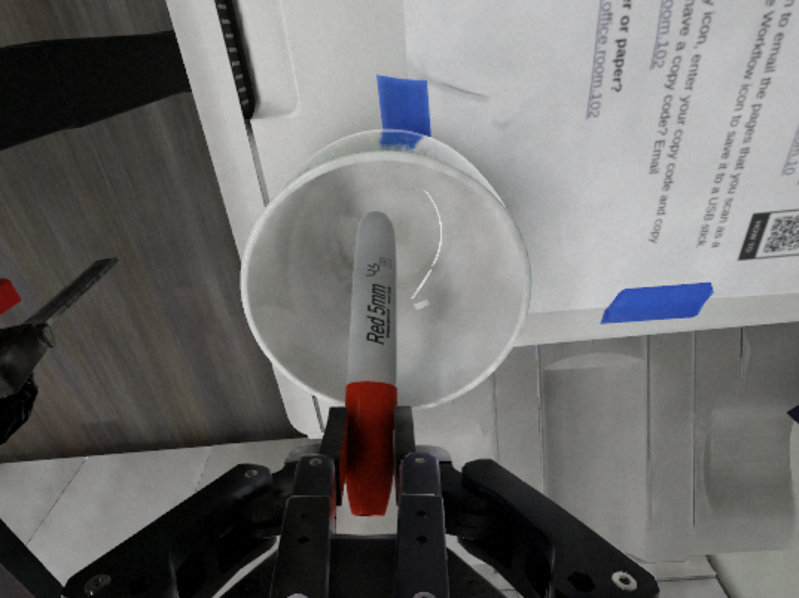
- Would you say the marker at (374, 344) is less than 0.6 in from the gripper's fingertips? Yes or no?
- No.
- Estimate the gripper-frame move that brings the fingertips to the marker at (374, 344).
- Right: 0.1 in, up: 1.2 in, forward: 0.6 in.
